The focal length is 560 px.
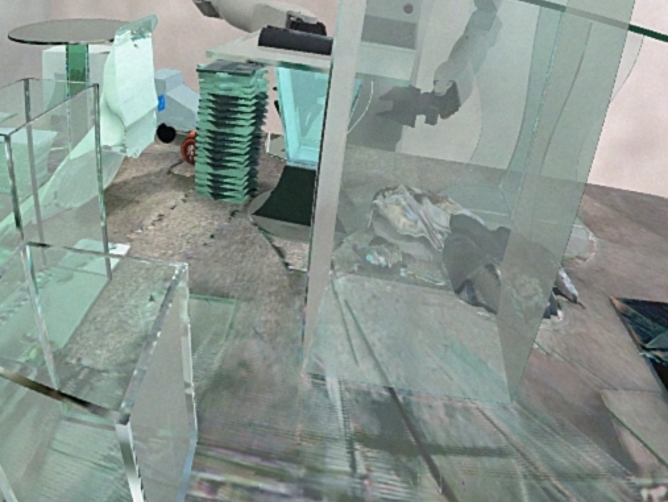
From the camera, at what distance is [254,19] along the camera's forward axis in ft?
3.887

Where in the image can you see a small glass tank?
[91,411]

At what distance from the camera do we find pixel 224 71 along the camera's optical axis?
34.13 inches

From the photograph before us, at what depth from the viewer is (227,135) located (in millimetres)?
926

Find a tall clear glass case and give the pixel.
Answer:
[422, 286]

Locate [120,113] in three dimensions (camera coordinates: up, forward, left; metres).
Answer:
(0.188, 0.757, 0.311)

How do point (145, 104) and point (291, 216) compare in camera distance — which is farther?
point (291, 216)

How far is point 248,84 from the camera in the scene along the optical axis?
898 mm

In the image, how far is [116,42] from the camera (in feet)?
2.456

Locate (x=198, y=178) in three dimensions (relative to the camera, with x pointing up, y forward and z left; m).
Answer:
(0.126, 0.992, 0.246)

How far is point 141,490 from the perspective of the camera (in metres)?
0.318

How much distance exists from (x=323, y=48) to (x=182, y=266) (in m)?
0.496

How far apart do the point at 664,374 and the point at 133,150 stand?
2.779ft

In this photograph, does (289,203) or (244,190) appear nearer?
(289,203)

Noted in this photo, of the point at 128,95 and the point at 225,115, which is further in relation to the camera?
the point at 225,115

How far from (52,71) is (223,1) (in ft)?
1.454

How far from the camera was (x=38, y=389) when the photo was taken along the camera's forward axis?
0.970 feet

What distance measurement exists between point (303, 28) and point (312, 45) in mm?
328

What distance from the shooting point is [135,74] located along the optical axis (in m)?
0.760
